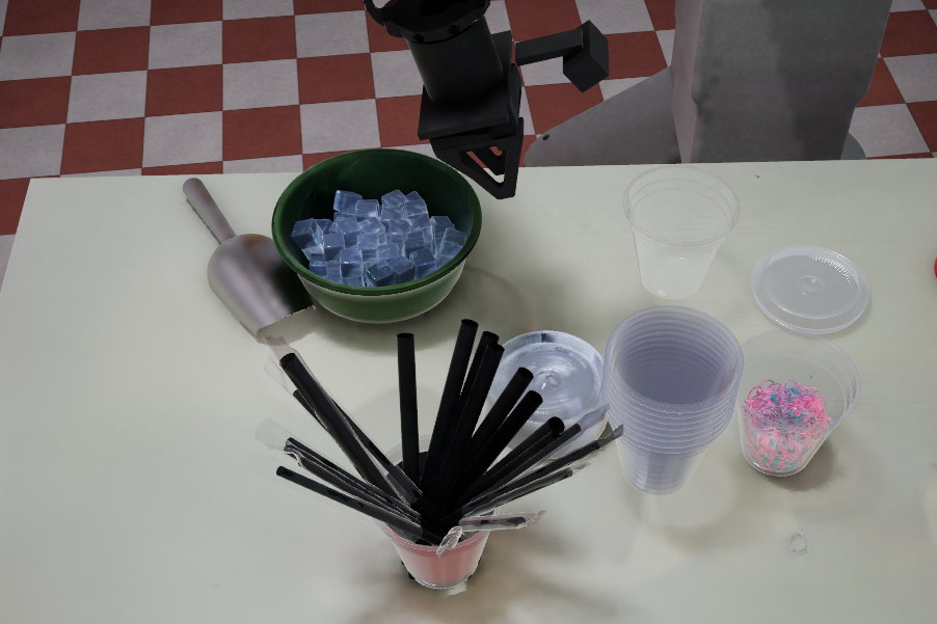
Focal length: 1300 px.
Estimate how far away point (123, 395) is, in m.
1.045
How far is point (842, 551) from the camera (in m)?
0.963
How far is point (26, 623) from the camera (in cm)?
91.5
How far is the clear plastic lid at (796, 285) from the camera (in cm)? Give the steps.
Physical size ≈ 10.2 cm
Opposite edges: (751, 277), (869, 300)
Size in pixels = √((869 − 751)² + (300 − 277)²) = 120 px
Distance = focal length × physical size / size in pixels = 1300 × 10.2 / 120 = 110.5 cm
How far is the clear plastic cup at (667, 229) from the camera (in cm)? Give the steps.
Physical size ≈ 10.4 cm
Opposite edges: (640, 277), (702, 169)
Size in pixels = √((702 − 640)² + (277 − 169)²) = 125 px
Distance = focal length × physical size / size in pixels = 1300 × 10.4 / 125 = 108.2 cm
